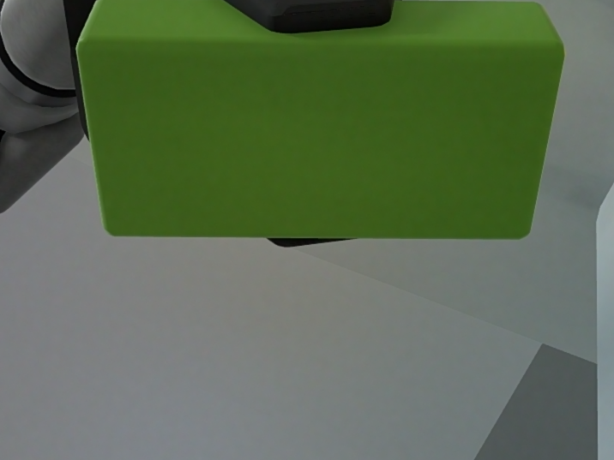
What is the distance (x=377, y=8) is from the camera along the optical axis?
0.362ft

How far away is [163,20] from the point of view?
112 mm

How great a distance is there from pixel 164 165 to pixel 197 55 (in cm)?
1.6

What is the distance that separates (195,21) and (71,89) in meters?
0.382

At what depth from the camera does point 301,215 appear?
0.400 feet

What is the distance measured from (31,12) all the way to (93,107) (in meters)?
0.329

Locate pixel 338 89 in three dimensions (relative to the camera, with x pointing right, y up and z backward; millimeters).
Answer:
(4, 17, -111)

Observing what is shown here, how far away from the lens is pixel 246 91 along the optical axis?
111 millimetres

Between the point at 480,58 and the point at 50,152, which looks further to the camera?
the point at 50,152

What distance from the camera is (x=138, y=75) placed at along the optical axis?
4.32 inches

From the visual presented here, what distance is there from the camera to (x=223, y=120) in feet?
0.372

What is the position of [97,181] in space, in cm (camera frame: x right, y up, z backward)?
(-2.7, 0.6, -11.9)

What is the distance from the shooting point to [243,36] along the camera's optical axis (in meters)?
0.109

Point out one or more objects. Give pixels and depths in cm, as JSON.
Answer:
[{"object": "green block", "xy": [249, 158], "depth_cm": 11.7}]

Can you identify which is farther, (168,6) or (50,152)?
(50,152)

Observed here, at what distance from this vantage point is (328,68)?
0.109 m

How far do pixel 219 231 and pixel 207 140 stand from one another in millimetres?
14
